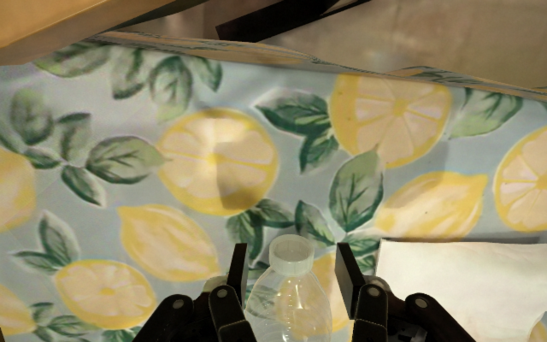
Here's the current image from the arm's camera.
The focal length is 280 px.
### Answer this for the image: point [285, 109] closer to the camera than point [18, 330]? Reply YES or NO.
YES

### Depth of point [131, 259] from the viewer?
0.217 meters

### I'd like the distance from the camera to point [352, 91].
0.169 meters

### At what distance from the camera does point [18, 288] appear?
0.227 meters

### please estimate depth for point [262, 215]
0.202 meters

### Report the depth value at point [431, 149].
0.183 meters

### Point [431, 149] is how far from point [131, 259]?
0.230 meters

